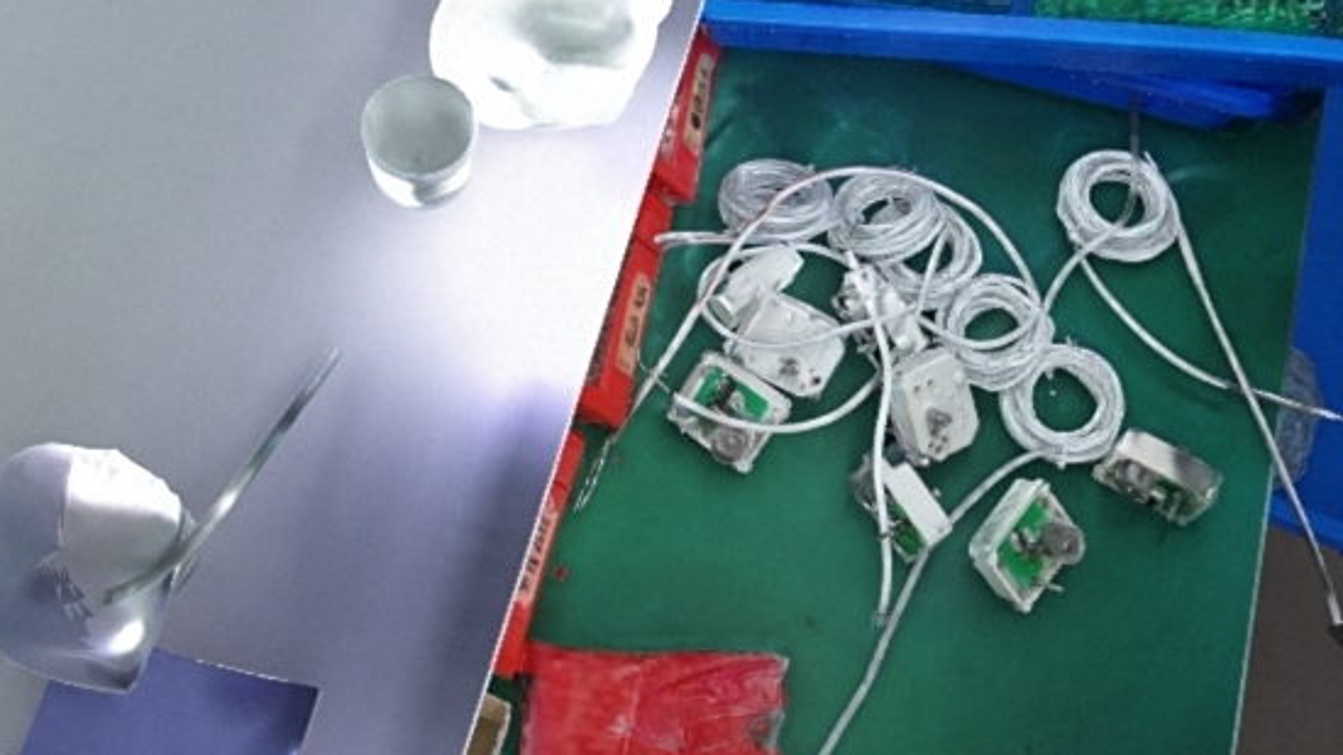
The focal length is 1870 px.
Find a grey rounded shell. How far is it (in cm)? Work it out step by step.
Position in the image: (32, 550)
Edge pixels: (69, 683), (110, 449)
Size in pixels = √((110 − 69)² + (683 − 449)²) = 238 px
Physical size ≈ 8.6 cm
Depth = focal length × physical size / size in pixels = 1870 × 8.6 / 238 = 67.6 cm
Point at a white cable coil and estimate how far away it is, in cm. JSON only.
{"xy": [1146, 233], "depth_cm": 129.8}
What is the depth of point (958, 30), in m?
1.211
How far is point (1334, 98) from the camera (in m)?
1.733
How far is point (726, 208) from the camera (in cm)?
128.3
